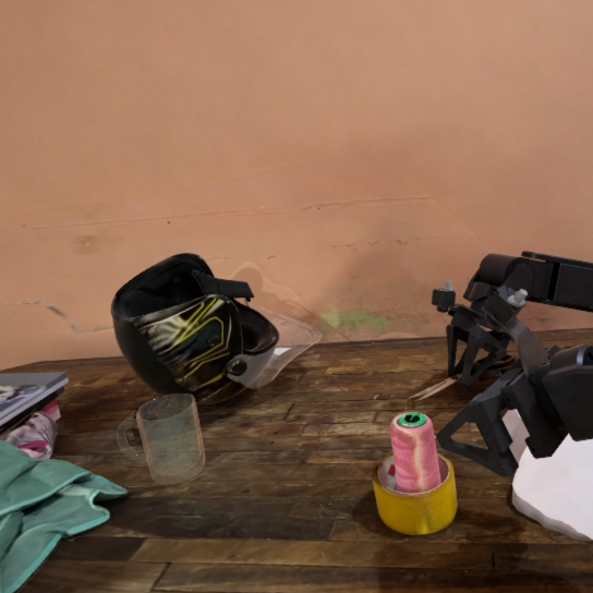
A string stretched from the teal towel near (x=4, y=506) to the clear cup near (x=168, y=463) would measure 8 inches.
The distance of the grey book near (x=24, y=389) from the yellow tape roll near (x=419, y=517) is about 27 inches.
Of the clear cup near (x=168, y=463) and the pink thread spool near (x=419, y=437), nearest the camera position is the pink thread spool.
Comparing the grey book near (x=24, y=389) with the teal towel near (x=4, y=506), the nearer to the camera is the teal towel.
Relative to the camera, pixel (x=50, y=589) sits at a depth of 25 inches.
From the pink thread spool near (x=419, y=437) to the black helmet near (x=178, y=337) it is 16 inches.
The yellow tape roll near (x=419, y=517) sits 23 inches from the camera.
